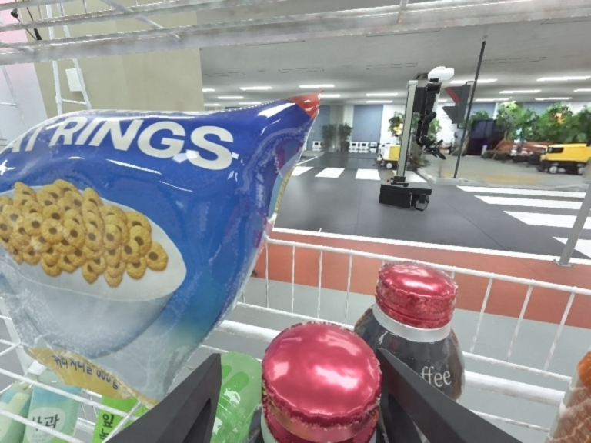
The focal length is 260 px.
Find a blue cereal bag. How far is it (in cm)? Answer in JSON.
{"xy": [91, 221], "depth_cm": 17.4}
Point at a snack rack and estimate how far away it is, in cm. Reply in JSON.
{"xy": [439, 15], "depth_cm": 15.6}
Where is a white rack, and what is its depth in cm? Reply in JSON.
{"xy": [58, 92], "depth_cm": 127.3}
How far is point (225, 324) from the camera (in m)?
0.283
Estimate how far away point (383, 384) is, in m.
0.094
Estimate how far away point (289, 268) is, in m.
1.755
